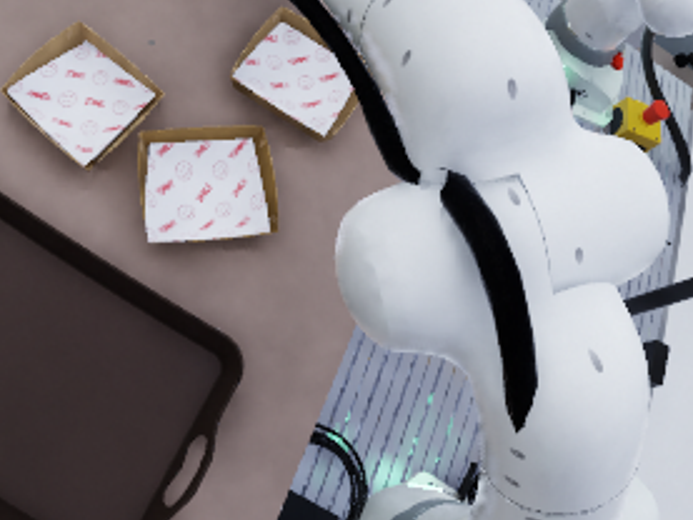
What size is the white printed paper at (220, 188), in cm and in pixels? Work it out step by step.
Actual size ~ 13.1 cm
Edge pixels: (145, 193), (262, 186)
Apparent size = sqrt((262 - 145)**2 + (193 - 186)**2) = 117 px
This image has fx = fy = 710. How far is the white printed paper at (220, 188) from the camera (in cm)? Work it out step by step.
Distance = focal length * actual size / apparent size = 710 * 13.1 / 117 = 79.5 cm
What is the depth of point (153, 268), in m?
0.73
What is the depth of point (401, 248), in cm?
38.6
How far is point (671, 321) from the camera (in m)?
1.16
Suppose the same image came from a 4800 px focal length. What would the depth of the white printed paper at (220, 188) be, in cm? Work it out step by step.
Distance = focal length * actual size / apparent size = 4800 * 13.1 / 117 = 537.4 cm
